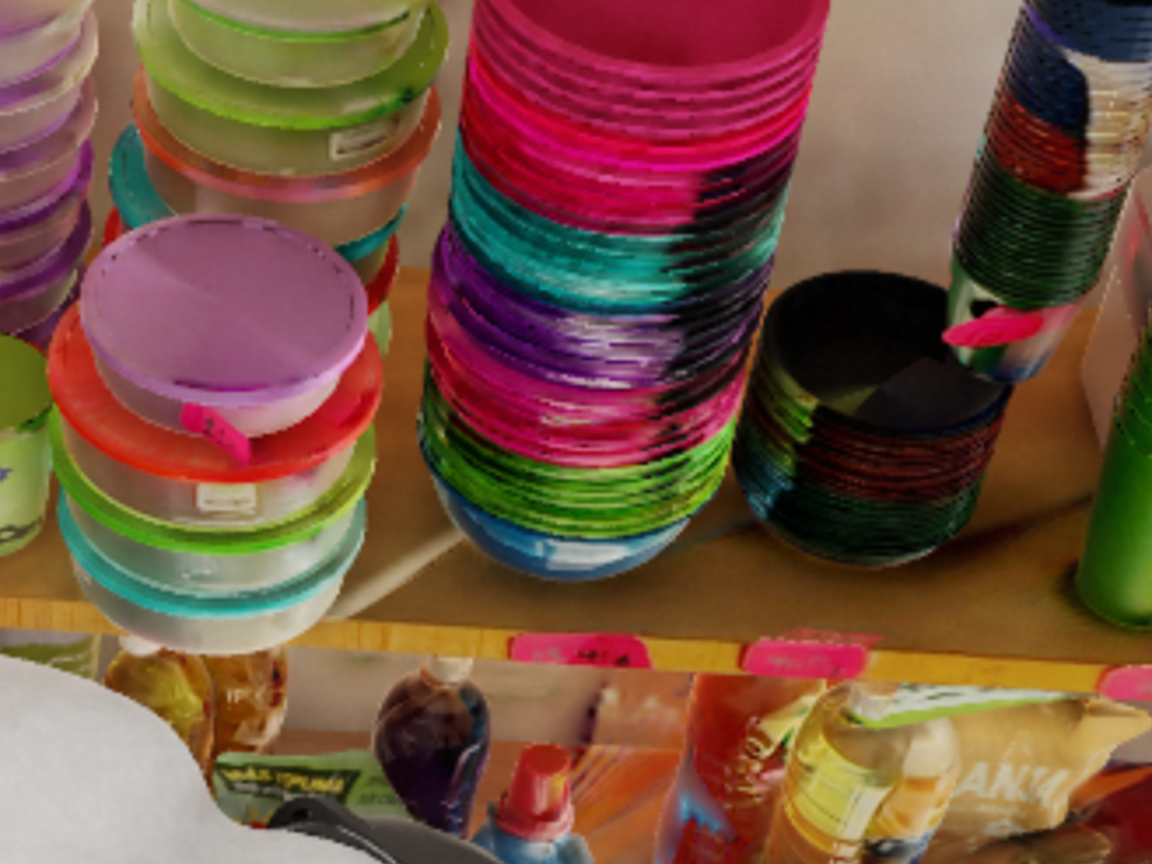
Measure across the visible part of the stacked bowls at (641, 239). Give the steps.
Real size ~ 14.8 cm
Edge pixels: (448, 197), (773, 268)
Apparent size = sqrt((773 - 448)**2 + (268 - 197)**2) = 333 px
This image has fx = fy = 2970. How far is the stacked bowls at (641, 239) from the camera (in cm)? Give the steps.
Distance = focal length * real size / apparent size = 2970 * 14.8 / 333 = 132.0 cm
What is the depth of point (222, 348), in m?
1.314
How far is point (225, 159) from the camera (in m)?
1.383
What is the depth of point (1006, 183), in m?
1.337
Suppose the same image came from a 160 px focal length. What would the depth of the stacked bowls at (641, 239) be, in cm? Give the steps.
Distance = focal length * real size / apparent size = 160 * 14.8 / 333 = 7.1 cm
